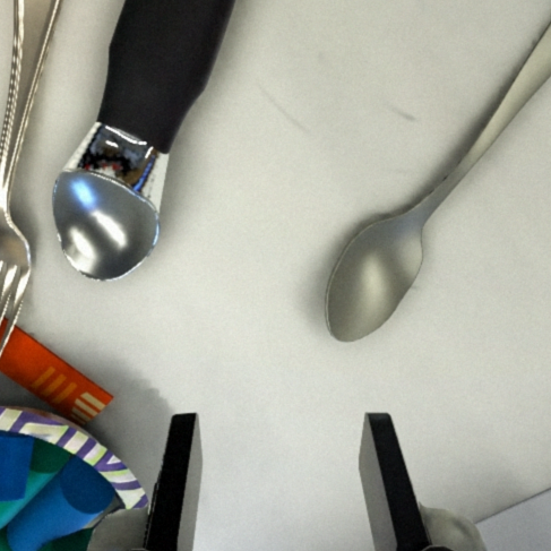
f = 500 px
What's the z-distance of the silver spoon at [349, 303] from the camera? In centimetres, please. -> Estimated at 23.0 centimetres.
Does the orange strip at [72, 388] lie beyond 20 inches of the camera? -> Nope
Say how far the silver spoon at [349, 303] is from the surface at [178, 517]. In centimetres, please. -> roughly 14.0 centimetres
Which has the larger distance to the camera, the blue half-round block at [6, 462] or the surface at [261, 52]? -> the blue half-round block at [6, 462]
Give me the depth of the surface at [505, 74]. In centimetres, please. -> Somewhere near 19.8 centimetres.
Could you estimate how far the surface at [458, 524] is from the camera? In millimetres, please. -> About 110 millimetres from the camera.
